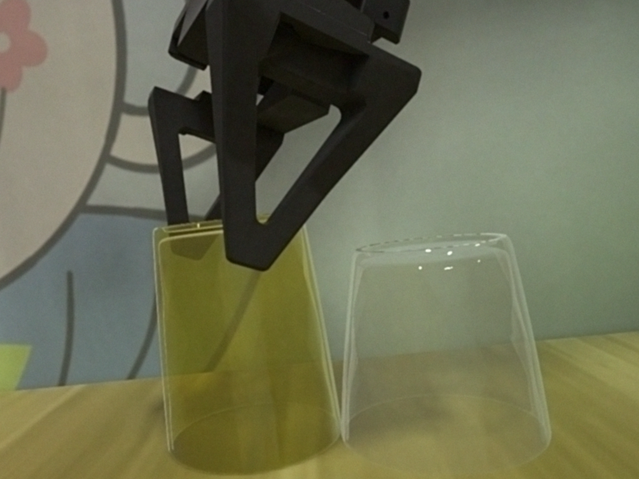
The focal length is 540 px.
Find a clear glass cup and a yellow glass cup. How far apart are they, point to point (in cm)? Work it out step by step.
Clear glass cup: pixel (431, 413), depth ≈ 17.9 cm
Yellow glass cup: pixel (258, 415), depth ≈ 19.5 cm
Gap across the image ≈ 5.8 cm
Depth gap = 19.5 - 17.9 = 1.6 cm
Straight-line distance = sqrt(gap across the image^2 + depth gap^2) = sqrt(5.8^2 + 1.6^2) = 6.0 cm
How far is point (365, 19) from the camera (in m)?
0.16
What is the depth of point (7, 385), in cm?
36.8
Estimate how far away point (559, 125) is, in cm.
31.9
